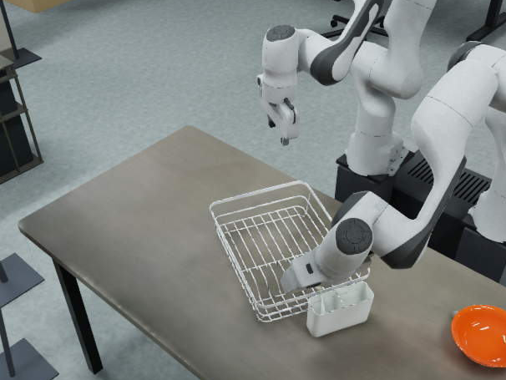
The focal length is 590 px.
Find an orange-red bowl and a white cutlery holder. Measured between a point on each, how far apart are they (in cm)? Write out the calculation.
Orange-red bowl: at (497, 342), depth ≈ 137.0 cm
White cutlery holder: at (338, 313), depth ≈ 135.4 cm
Gap across the image ≈ 37.7 cm
Depth gap = 137.0 - 135.4 = 1.6 cm
Straight-line distance = √(gap across the image² + depth gap²) = √(37.7² + 1.6²) = 37.7 cm
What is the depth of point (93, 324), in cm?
236.1
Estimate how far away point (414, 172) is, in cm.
202.9
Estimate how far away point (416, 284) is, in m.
1.524
